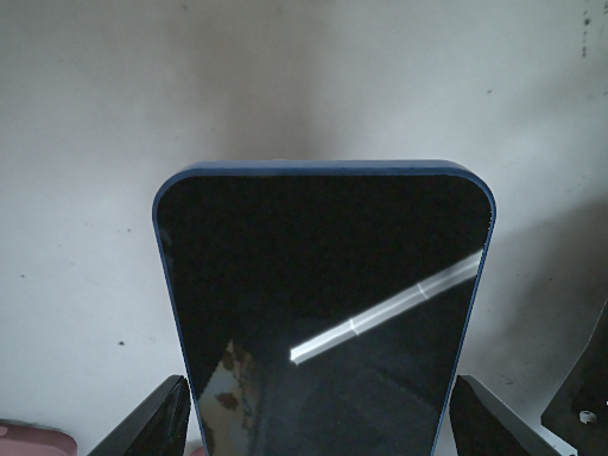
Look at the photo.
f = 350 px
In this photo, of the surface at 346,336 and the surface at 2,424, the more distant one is the surface at 2,424.
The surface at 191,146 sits 144 mm from the camera.
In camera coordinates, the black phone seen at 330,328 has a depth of 84 mm.
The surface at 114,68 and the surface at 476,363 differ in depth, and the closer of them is the surface at 114,68.
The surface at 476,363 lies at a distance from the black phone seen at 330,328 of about 168 mm.
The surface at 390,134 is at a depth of 142 mm.
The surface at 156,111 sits 137 mm from the camera.
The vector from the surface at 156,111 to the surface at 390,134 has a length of 94 mm.
